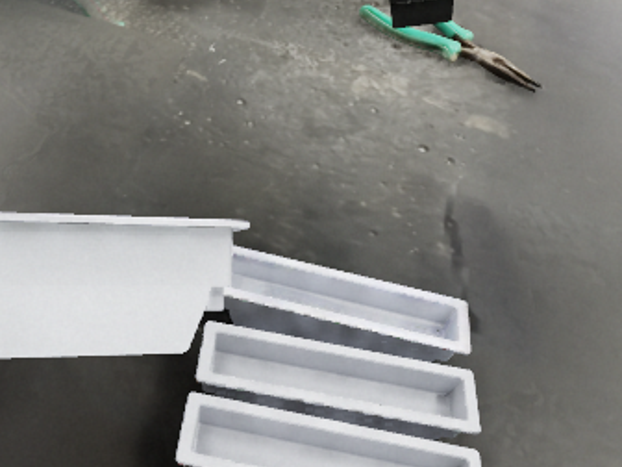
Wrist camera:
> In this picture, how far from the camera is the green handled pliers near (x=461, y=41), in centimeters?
62.0 cm
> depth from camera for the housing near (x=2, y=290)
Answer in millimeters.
169 mm
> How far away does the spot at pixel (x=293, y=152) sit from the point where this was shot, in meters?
0.486 m
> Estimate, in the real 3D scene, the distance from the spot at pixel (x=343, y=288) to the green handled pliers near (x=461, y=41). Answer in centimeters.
33.7 cm
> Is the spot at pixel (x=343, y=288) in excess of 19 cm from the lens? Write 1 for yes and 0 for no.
1
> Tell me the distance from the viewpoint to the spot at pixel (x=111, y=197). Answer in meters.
0.418 m
